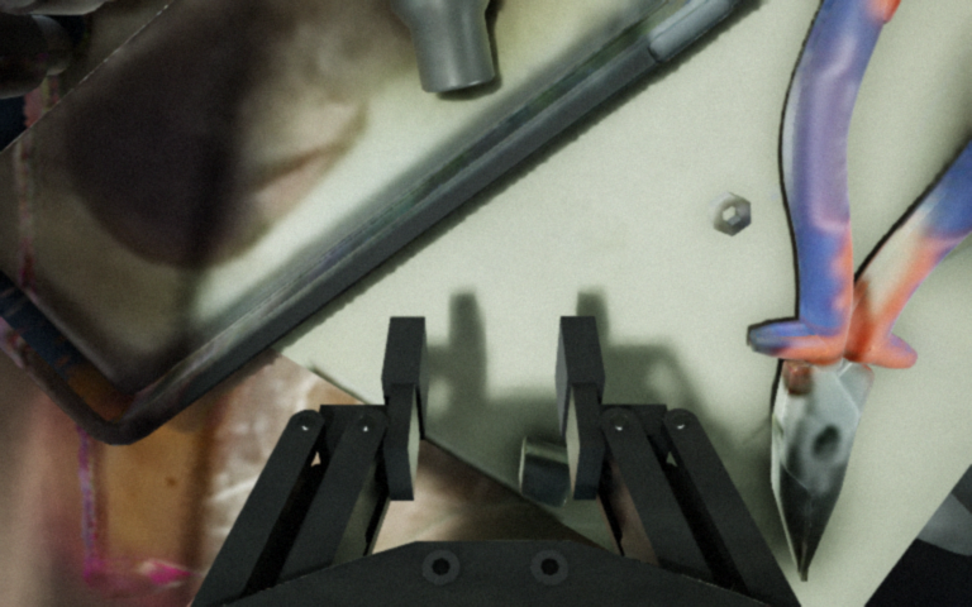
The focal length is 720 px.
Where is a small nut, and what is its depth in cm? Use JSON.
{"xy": [716, 210], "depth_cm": 18.6}
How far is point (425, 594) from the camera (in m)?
0.097
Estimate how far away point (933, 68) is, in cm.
17.7
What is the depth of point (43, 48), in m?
0.154
